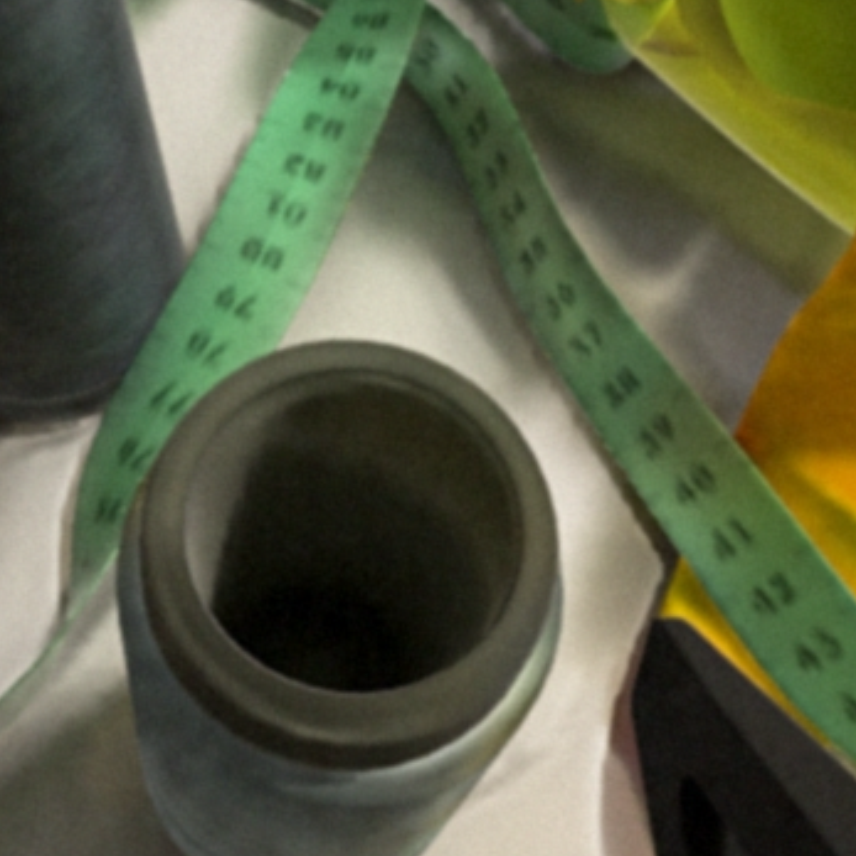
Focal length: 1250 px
> How far do I shift left or right to line up with the green tape measure at (x=556, y=277)? Use meters.
0.050 to the right
> How far must I push the gripper forward so the fingertips line up with the pale blue-green thread cone at (x=257, y=625)? Use meters. Number only.
0.022
> 0.17 m forward along the gripper axis — would that still leave it short of the green tape measure at (x=556, y=277)? Reply YES or NO.
NO
> Say how far the tool tip is from the spot at (x=798, y=630). Use meters. Number only.
0.104
> How far should the hand move laterally to line up with the pale blue-green thread cone at (x=257, y=625)? Use meters.
0.004 to the left
